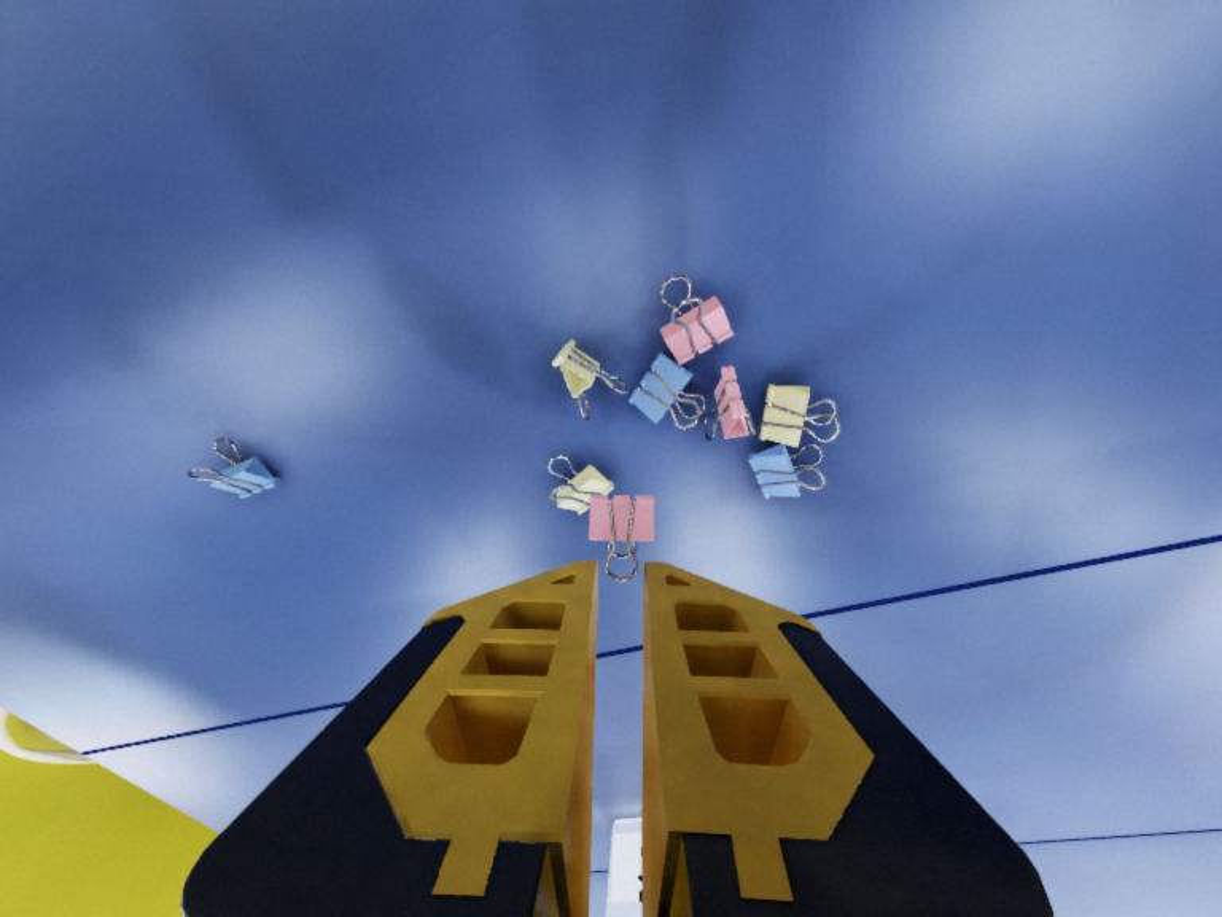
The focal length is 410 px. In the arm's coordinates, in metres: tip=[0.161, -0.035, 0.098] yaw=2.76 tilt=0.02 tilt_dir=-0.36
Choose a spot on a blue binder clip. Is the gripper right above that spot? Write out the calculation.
Blue binder clip: at (661, 392)
Where the gripper would land: (624, 492)
Offset right in the picture ≈ 0.008 m
Offset up in the picture ≈ 0.033 m
Picture right, in the arm's axes = (cos(yaw), sin(yaw)) = (cos(2.76), sin(2.76)) = (-0.928, 0.372)
Picture up, in the arm's axes = (-sin(yaw), cos(yaw)) = (-0.372, -0.928)
Move = offset right × picture right + offset up × picture up = 0.008 × (-0.928, 0.372) + 0.033 × (-0.372, -0.928) = (-0.020, -0.028) m
Target = tip + move = (0.161, -0.035) + (-0.020, -0.028) = (0.141, -0.063) m
Distance to move = √((-0.020)² + (-0.028)²) = 0.034 m
Lined up (within 0.02 m)? 0.034 ≥ 0.02, so no
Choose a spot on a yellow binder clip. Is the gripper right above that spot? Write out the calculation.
Yellow binder clip: at (793, 416)
Where the gripper would land: (624, 492)
Offset right in the picture ≈ 0.041 m
Offset up in the picture ≈ 0.028 m
Picture right, in the arm's axes = (cos(yaw), sin(yaw)) = (cos(2.76), sin(2.76)) = (-0.928, 0.372)
Picture up, in the arm's axes = (-sin(yaw), cos(yaw)) = (-0.372, -0.928)
Move = offset right × picture right + offset up × picture up = 0.041 × (-0.928, 0.372) + 0.028 × (-0.372, -0.928) = (-0.048, -0.011) m
Target = tip + move = (0.161, -0.035) + (-0.048, -0.011) = (0.113, -0.046) m
Distance to move = √((-0.048)² + (-0.011)²) = 0.049 m
Lined up (within 0.02 m)? 0.049 ≥ 0.02, so no
